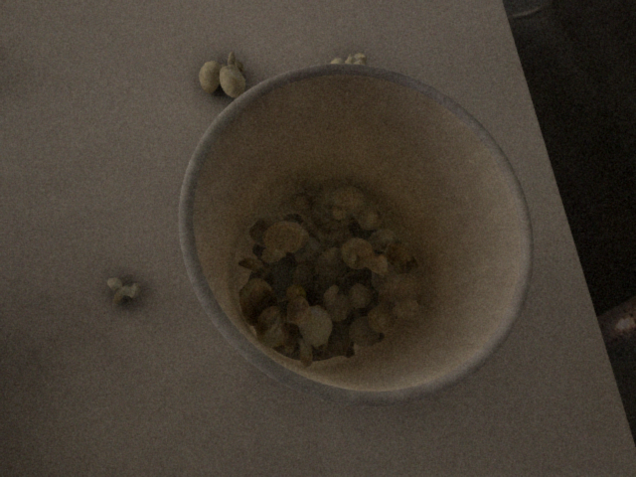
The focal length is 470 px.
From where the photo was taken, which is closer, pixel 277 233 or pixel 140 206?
pixel 277 233

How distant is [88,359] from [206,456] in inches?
2.56

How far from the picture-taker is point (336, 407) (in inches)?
8.32

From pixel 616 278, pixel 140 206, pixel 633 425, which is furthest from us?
pixel 633 425

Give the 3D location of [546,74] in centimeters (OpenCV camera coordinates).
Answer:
(34.4, -24.8, 71.3)

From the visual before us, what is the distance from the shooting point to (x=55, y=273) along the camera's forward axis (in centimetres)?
21.2

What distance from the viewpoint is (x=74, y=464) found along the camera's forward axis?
0.624ft

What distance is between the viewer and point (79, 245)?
0.217 meters

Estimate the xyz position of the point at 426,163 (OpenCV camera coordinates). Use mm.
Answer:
(35, -24, 152)

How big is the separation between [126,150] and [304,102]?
0.133 meters

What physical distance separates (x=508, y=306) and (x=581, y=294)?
0.520ft

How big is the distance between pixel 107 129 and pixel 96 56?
0.044m

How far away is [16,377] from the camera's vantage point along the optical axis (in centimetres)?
19.7

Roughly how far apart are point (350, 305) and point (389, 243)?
27 mm

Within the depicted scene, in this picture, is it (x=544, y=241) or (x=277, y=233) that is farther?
(x=544, y=241)

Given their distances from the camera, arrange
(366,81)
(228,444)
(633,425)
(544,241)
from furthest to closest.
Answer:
(633,425), (544,241), (228,444), (366,81)

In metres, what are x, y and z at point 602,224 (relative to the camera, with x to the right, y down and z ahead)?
(0.382, -0.019, 0.635)

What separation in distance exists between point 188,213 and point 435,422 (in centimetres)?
16.2

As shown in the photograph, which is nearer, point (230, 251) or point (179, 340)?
point (230, 251)

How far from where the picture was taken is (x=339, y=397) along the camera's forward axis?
0.102 metres

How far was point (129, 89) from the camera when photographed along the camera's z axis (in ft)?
0.804

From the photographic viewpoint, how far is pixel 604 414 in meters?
0.228

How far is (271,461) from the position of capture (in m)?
0.201
